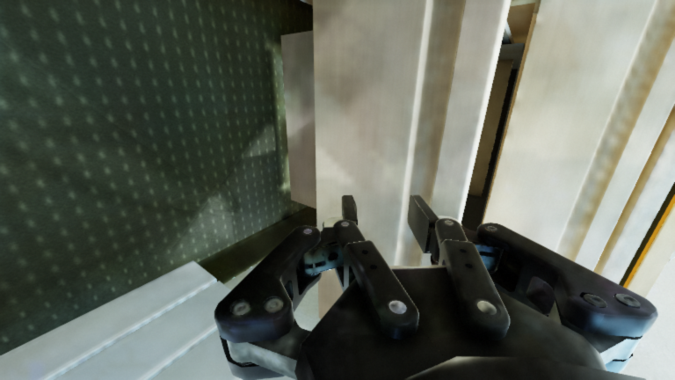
Which one's nearer to the gripper jaws — pixel (599, 229) or pixel (418, 112)? Answer: It's pixel (418, 112).
Determine whether pixel (523, 162) is positioned to the right of the gripper in the frame. Answer: yep
For this image, determine the depth of pixel (523, 162). Answer: 34.4 cm or so.
